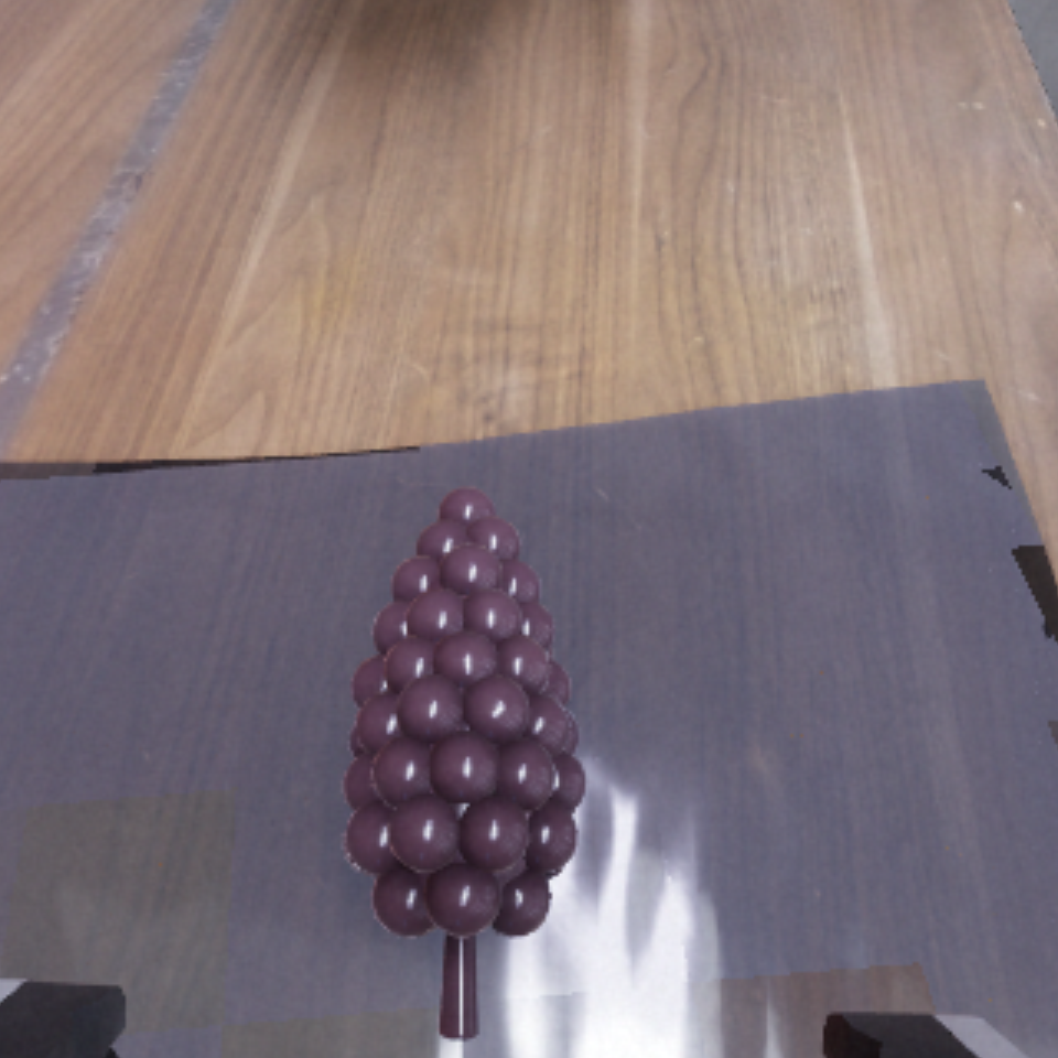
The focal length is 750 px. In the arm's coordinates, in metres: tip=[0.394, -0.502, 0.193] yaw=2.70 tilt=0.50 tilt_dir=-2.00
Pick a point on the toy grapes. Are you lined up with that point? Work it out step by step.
Toy grapes: pixel (490, 778)
Where the gripper would land: (469, 1024)
Gap right in the image ≈ 0.003 m
Gap up in the image ≈ 0.049 m
Image right, in the arm's axes = (cos(yaw), sin(yaw)) = (cos(2.70), sin(2.70)) = (-0.904, 0.427)
Image up, in the arm's axes = (-sin(yaw), cos(yaw)) = (-0.427, -0.904)
Move = gap right * image right + gap up * image up = 0.003 * (-0.904, 0.427) + 0.049 * (-0.427, -0.904) = (-0.024, -0.043) m
Target = tip + move = (0.394, -0.502) + (-0.024, -0.043) = (0.370, -0.545) m
Distance to move = sqrt((-0.024)^2 + (-0.043)^2) = 0.049 m
Lined up (within 0.02 m)? 0.049 >= 0.02, so no
